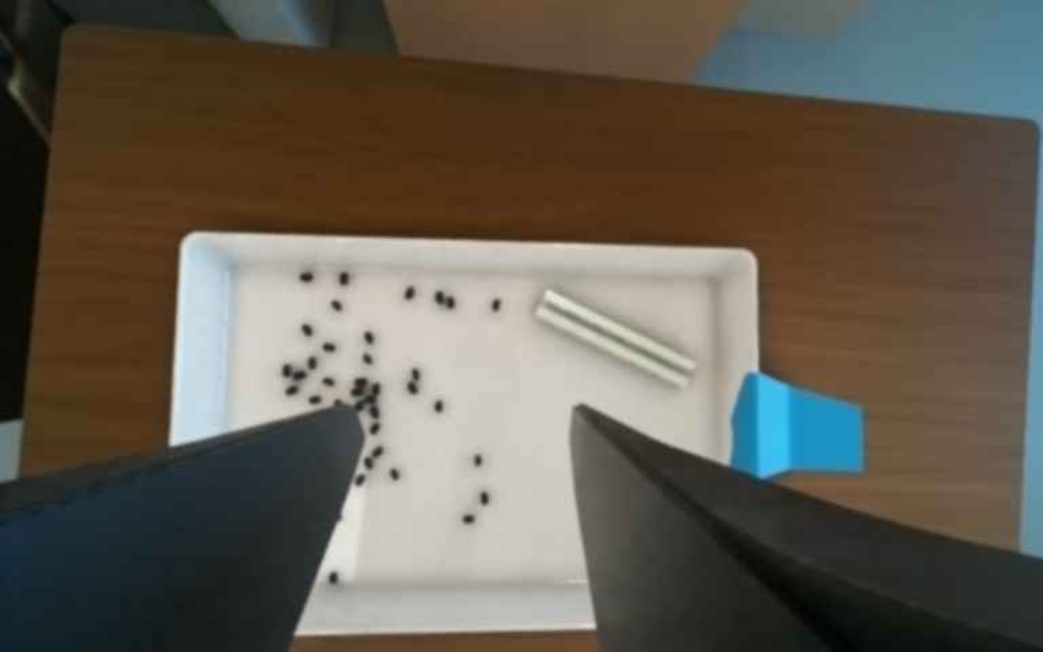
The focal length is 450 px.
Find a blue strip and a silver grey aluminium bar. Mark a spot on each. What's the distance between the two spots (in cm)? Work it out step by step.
Blue strip: at (818, 435), depth ≈ 35.2 cm
Silver grey aluminium bar: at (575, 325), depth ≈ 32.2 cm
Offset across the image ≈ 21.4 cm
Depth offset = 35.2 - 32.2 = 3.0 cm
Distance = √(offset across the image² + depth offset²) = √(21.4² + 3.0²) = 21.6 cm
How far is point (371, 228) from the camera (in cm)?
33.9
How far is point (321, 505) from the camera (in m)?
0.079
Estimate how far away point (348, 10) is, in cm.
109.4
